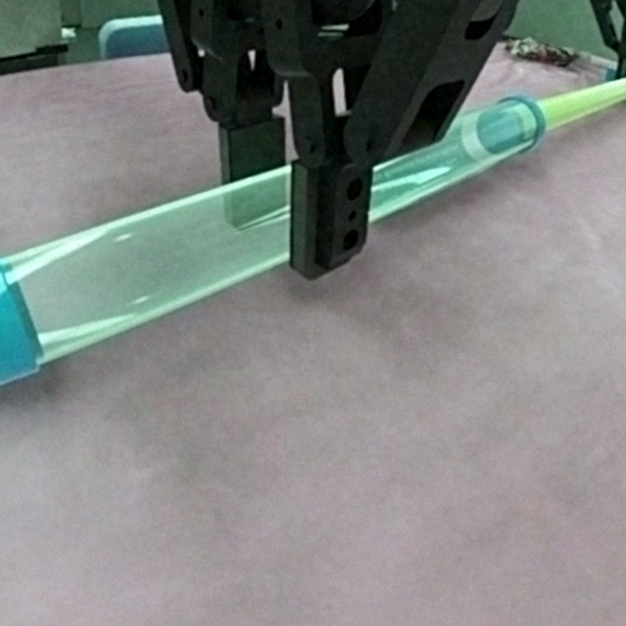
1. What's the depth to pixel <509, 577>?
Pixel <509, 577> appears at a camera distance of 0.090 m.
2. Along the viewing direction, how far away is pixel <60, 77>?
Seen from the camera, pixel <60, 77> lies at a depth of 0.412 m.
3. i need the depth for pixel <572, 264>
By my estimate, pixel <572, 264> is 0.182 m from the camera.
